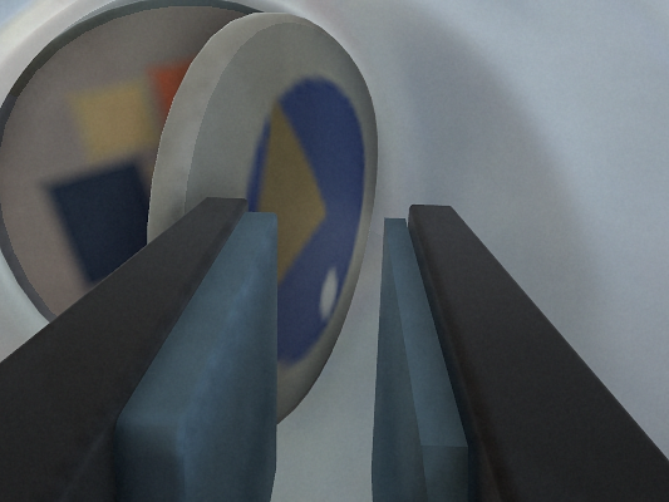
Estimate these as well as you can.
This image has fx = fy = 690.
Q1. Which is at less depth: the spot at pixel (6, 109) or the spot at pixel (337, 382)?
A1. spot at pixel (6, 109)

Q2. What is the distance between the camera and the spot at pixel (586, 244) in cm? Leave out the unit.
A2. 8.0

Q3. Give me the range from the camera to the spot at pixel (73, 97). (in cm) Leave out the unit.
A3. 10.2

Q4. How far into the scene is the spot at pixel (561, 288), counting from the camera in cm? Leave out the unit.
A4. 8.6

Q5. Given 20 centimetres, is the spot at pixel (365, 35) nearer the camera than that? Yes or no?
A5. yes

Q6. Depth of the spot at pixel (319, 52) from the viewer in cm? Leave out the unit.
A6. 10.1

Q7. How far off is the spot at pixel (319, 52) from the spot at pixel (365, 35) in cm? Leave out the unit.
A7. 0.8

